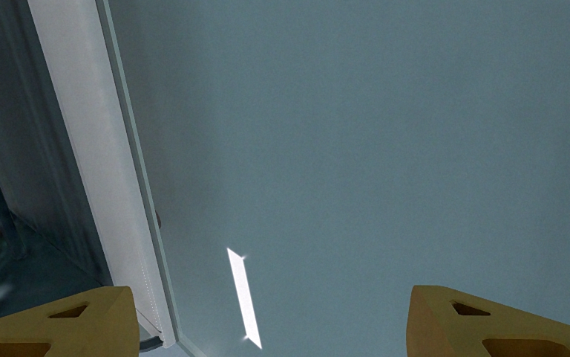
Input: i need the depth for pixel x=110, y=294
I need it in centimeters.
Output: 8.9
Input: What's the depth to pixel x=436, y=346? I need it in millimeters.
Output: 80
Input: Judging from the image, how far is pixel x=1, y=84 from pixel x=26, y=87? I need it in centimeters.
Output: 2.7
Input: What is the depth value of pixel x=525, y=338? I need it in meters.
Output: 0.074
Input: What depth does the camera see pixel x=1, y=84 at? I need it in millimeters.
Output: 237
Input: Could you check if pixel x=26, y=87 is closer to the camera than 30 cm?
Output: yes
